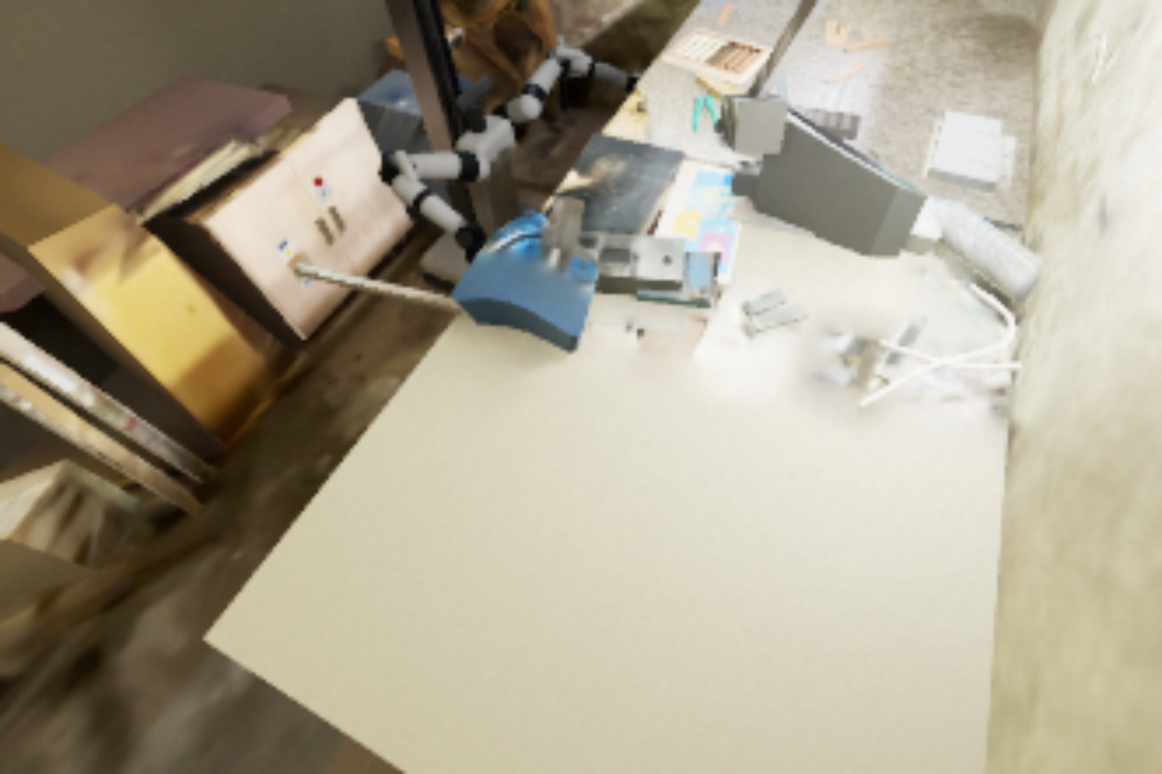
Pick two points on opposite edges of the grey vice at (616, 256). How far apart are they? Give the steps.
Physical span ≈ 32.6 cm
Endpoints: (546, 230), (713, 293)
Span in pixels = √((713 − 546)² + (293 − 230)²) = 178 px
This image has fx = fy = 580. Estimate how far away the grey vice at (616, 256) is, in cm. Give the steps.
Distance = focal length × physical span ÷ span in pixels = 580 × 32.6 ÷ 178 = 106.2 cm
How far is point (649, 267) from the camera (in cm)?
104.5
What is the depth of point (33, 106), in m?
1.759
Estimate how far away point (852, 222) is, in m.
1.075
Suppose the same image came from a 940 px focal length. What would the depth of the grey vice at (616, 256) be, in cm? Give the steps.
Distance = focal length × physical span ÷ span in pixels = 940 × 32.6 ÷ 178 = 172.2 cm
